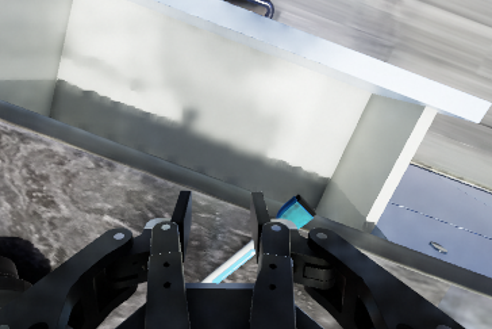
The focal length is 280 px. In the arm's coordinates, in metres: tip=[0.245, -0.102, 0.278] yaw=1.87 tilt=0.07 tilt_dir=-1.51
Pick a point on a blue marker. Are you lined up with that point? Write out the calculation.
Blue marker: at (225, 270)
Spot straight below the gripper: (232, 126)
Error right in the picture ≈ 0.000 m
Error up in the picture ≈ -0.077 m
Picture right, in the arm's axes = (cos(yaw), sin(yaw)) = (cos(1.87), sin(1.87)) = (-0.295, 0.956)
Picture up, in the arm's axes = (-sin(yaw), cos(yaw)) = (-0.956, -0.295)
Move = error right · picture right + error up · picture up = 0.000 · (-0.295, 0.956) + (-0.077) · (-0.956, -0.295) = (0.074, 0.023) m
Goal = tip + move = (0.245, -0.102) + (0.074, 0.023) = (0.319, -0.079) m
Length of the move = √(0.074² + 0.023²) = 0.077 m
Lined up (within 0.02 m)? 0.077 ≥ 0.02, so no
